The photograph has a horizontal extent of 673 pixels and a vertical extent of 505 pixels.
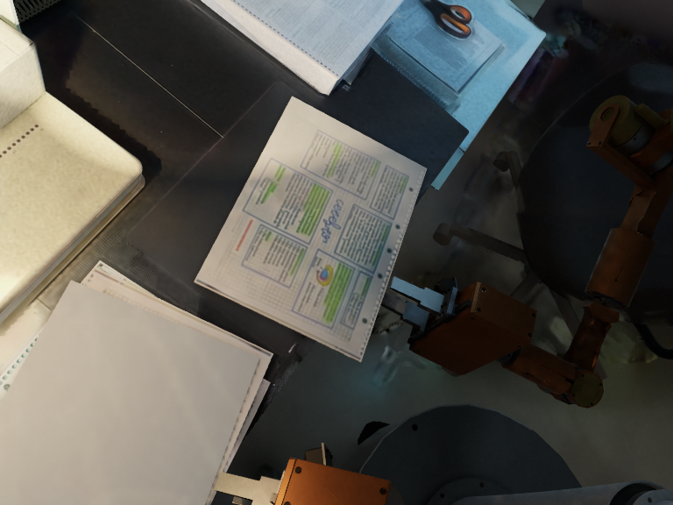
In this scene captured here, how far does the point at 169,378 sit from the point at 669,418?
1.69 m

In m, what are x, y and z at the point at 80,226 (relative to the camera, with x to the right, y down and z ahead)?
(-0.260, -0.026, 0.649)

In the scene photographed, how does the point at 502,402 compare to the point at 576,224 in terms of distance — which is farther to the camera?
the point at 502,402

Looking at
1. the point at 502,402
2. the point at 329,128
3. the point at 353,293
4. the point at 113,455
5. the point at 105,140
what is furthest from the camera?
the point at 502,402

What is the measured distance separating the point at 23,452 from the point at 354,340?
35.2 cm

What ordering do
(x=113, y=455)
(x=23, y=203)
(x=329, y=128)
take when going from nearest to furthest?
(x=113, y=455) → (x=23, y=203) → (x=329, y=128)

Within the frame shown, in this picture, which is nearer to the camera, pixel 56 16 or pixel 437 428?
pixel 56 16

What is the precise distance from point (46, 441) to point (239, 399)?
0.598 ft

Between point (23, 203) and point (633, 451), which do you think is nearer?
point (23, 203)

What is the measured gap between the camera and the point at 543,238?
1.43 metres

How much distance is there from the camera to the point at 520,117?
215.5 centimetres

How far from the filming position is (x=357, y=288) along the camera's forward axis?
2.516 feet

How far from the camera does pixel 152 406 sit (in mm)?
627

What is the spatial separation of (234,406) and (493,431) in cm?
75.6

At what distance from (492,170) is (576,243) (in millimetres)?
618

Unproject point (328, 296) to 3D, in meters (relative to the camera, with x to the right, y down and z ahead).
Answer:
(-0.010, 0.052, 0.749)

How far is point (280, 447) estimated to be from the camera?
1.44m

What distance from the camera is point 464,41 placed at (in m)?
1.22

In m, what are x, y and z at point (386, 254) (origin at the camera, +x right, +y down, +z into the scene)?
(0.063, 0.003, 0.801)

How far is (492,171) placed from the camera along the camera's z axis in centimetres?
201.0

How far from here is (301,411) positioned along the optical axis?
4.876ft

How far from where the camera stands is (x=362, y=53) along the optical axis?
91.0 cm

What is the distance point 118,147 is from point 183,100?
131 mm
